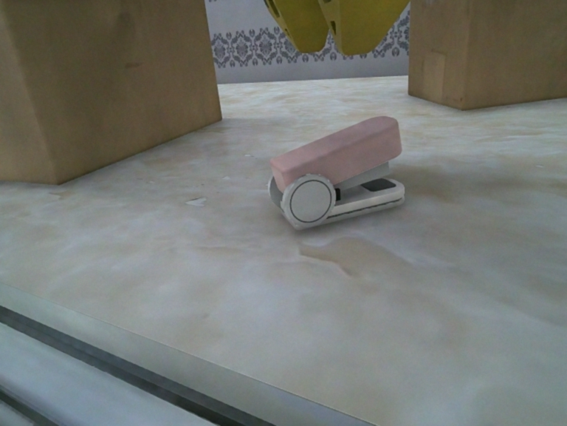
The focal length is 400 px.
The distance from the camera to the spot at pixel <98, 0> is 31 centimeters.
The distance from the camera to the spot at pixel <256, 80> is 87 centimeters.
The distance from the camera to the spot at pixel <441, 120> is 37 centimeters.
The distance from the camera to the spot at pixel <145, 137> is 37 centimeters.
